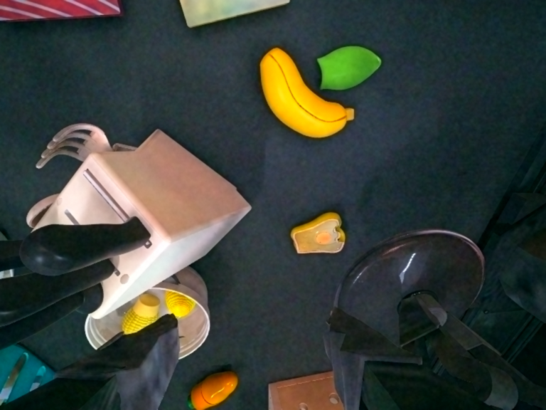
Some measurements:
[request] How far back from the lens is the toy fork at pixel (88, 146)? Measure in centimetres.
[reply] 15.9 centimetres
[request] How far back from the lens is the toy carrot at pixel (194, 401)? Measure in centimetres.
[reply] 40.4 centimetres
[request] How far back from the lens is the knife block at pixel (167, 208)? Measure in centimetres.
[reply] 15.8 centimetres
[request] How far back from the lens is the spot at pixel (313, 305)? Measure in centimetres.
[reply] 39.4 centimetres
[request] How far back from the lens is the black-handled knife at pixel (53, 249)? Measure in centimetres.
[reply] 9.2 centimetres
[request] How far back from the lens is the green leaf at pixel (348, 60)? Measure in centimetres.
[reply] 23.4 centimetres
